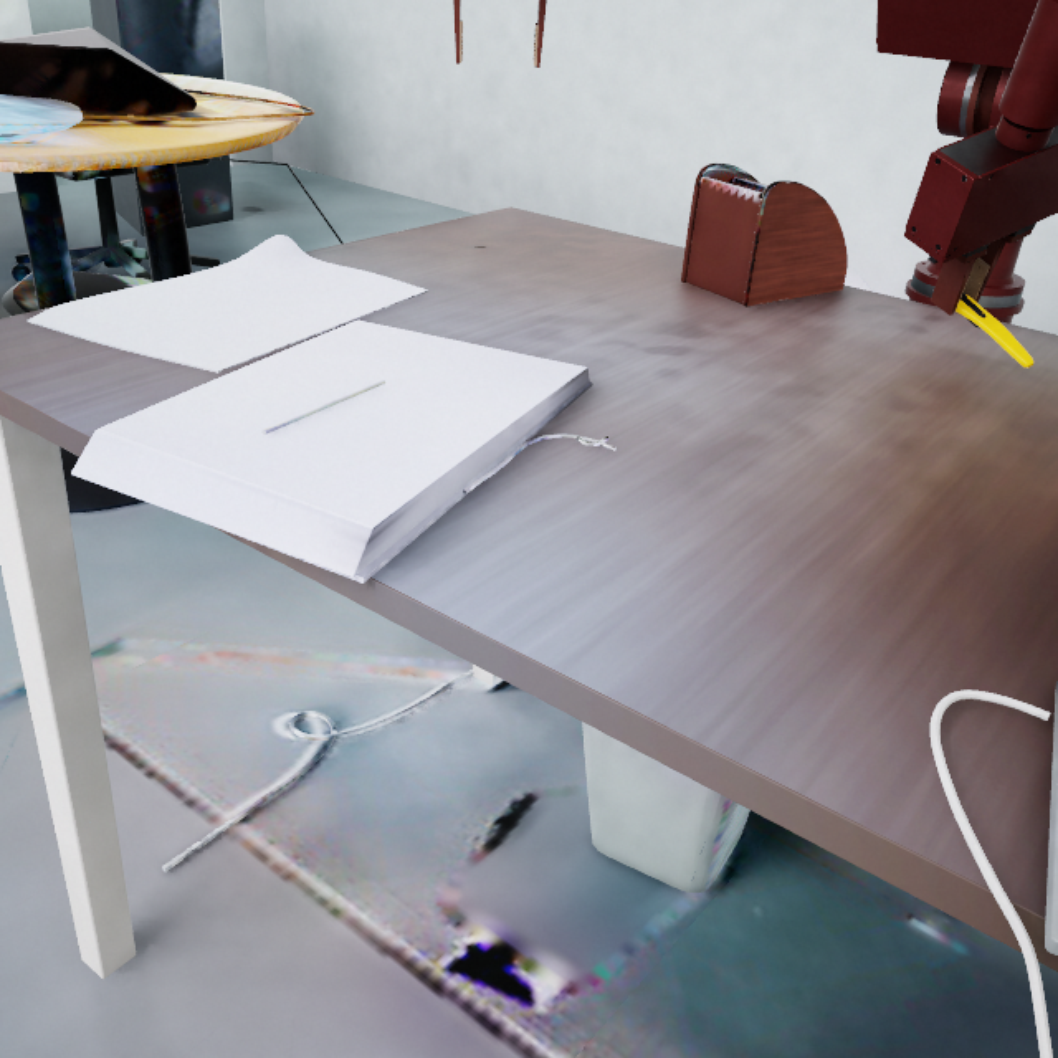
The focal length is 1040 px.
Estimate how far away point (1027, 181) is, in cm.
77.9
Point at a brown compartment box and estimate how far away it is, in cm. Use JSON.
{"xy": [777, 247], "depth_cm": 107.1}
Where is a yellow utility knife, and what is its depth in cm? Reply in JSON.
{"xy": [1020, 356], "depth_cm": 84.9}
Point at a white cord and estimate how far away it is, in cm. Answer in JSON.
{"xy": [333, 728], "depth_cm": 158.4}
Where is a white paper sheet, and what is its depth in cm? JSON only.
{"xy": [306, 301], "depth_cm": 100.2}
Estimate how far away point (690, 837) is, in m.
1.27
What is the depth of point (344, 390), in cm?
75.2
